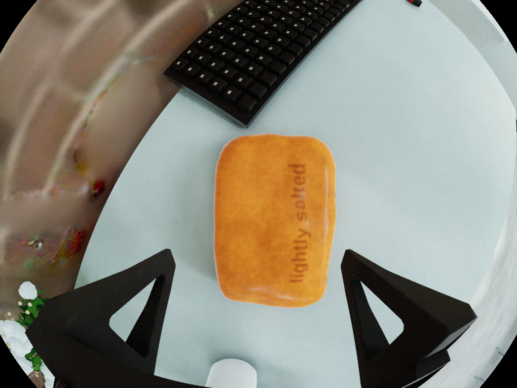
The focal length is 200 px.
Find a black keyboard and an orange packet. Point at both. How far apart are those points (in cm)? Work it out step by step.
Black keyboard: at (240, 76), depth ≈ 19.3 cm
Orange packet: at (263, 262), depth ≈ 14.0 cm
Offset in the image plane ≈ 17.8 cm
Depth offset = 19.3 - 14.0 = 5.3 cm
Distance = sqrt(offset in the image plane^2 + depth offset^2) = sqrt(17.8^2 + 5.3^2) = 18.6 cm
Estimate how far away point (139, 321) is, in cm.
7.8
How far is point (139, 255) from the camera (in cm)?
21.3
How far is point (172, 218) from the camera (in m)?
0.212
